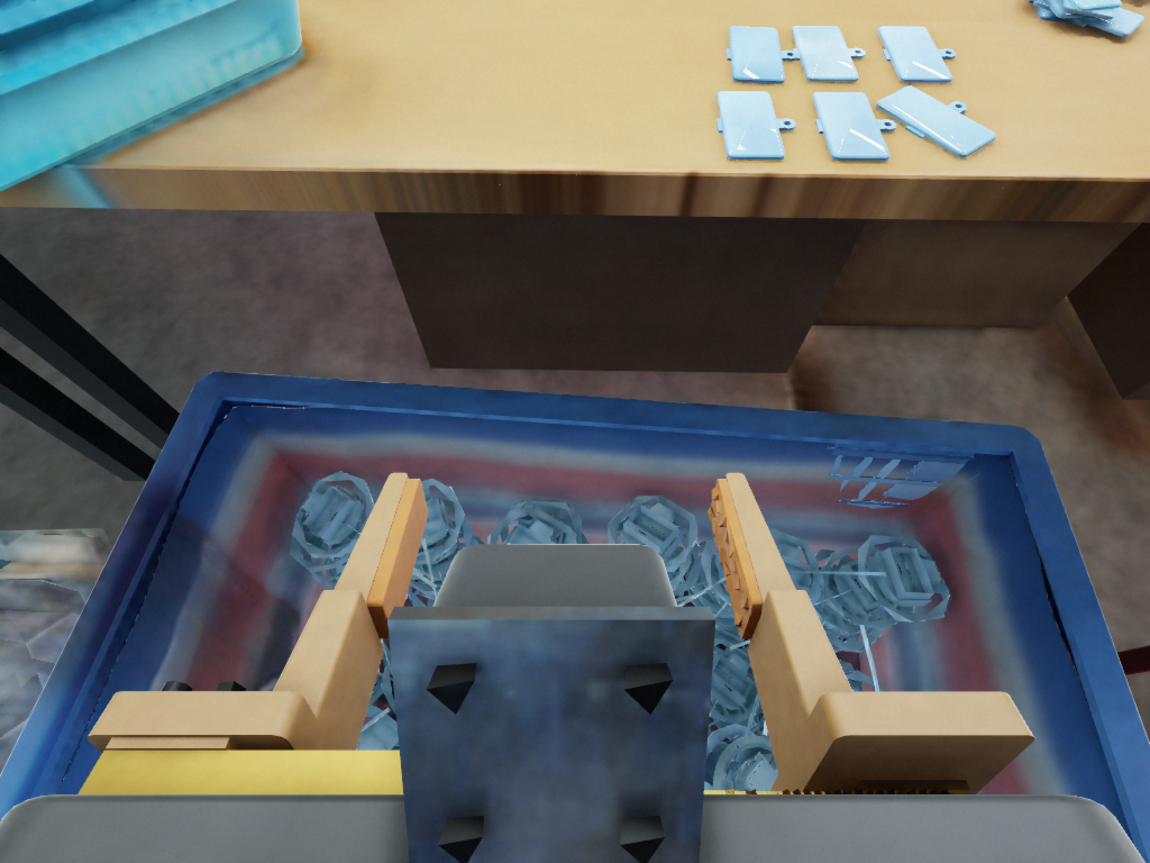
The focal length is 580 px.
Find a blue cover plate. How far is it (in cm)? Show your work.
Location: (854, 114)
Endpoints: (816, 126), (895, 126)
Size in pixels = 895 − 816 = 79 px
Real size ≈ 3.5 cm
Distance = focal length × real size / size in pixels = 580 × 3.5 / 79 = 25.7 cm
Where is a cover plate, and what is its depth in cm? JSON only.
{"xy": [1121, 26], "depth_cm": 29.9}
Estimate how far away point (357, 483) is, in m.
0.687
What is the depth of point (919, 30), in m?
0.301
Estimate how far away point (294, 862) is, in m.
0.064
